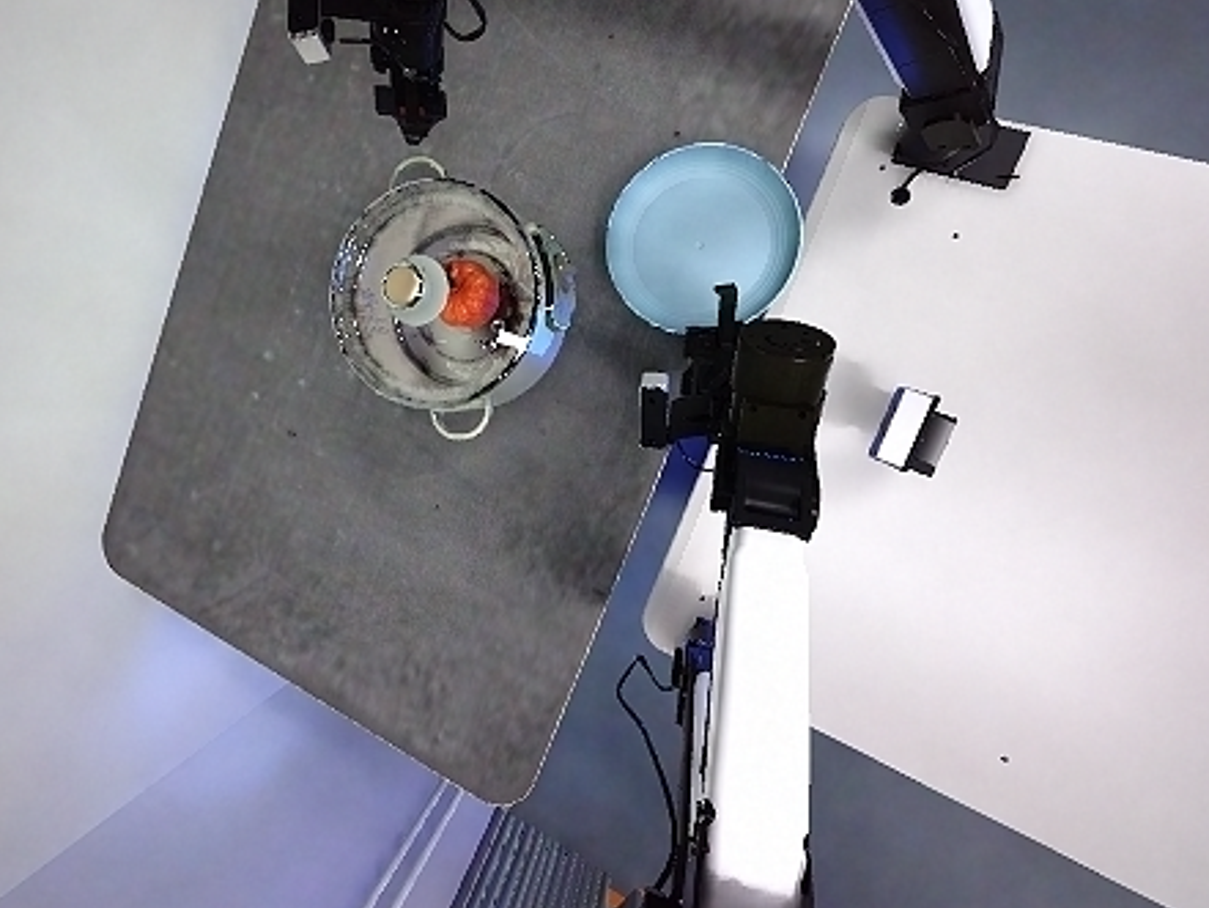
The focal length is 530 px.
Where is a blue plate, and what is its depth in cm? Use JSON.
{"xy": [708, 196], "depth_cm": 57.3}
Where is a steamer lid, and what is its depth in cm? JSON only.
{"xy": [470, 270], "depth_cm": 52.0}
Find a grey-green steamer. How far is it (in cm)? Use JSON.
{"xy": [560, 281], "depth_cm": 55.9}
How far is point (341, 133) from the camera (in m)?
0.737
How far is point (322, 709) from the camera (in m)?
1.569
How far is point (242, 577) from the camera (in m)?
0.788
